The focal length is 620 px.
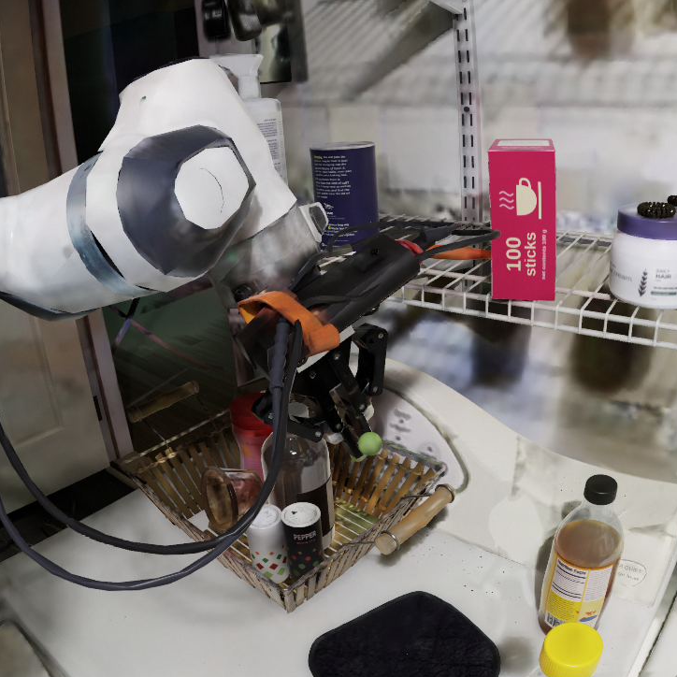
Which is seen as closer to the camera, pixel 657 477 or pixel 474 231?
pixel 474 231

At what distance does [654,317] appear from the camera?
0.825 m

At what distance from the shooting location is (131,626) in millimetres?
617

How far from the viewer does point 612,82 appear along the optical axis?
0.735m

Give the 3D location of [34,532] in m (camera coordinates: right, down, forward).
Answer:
(-1.105, 0.746, 2.038)

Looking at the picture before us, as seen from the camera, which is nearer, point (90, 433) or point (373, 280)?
point (373, 280)

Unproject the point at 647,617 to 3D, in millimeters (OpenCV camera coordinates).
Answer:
(331, 305, 568)

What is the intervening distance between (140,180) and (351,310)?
15.6 cm

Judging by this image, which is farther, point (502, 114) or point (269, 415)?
point (502, 114)

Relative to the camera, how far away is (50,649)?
0.580 metres

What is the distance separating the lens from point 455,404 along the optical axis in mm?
785

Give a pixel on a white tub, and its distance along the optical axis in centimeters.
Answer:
[637,261], 53.2 centimeters

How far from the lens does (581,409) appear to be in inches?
37.39

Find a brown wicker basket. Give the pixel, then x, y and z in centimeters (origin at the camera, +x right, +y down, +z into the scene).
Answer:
(422, 514), at (7.9, 16.6, 56.7)

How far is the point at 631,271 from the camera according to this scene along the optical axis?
540 millimetres

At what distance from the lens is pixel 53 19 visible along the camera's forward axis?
1579 mm

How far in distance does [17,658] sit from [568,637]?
0.592m

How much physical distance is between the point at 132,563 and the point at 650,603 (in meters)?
0.603

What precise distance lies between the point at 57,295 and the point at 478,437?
537 millimetres
